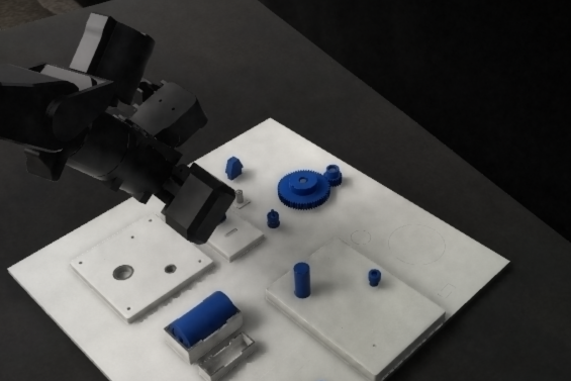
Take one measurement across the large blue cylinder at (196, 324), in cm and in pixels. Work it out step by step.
Physical span ≈ 6.1 cm
Opposite edges: (177, 338), (231, 300)
Span in pixels = √((231 - 177)² + (338 - 300)²) = 66 px
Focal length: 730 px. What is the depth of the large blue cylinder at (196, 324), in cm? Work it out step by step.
Distance = focal length · physical span / span in pixels = 730 · 6.1 / 66 = 67.5 cm
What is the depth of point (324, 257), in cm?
77.5
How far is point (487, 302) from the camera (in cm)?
75.2
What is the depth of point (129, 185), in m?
0.68
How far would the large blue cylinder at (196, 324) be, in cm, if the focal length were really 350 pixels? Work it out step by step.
Distance = focal length · physical span / span in pixels = 350 · 6.1 / 66 = 32.3 cm
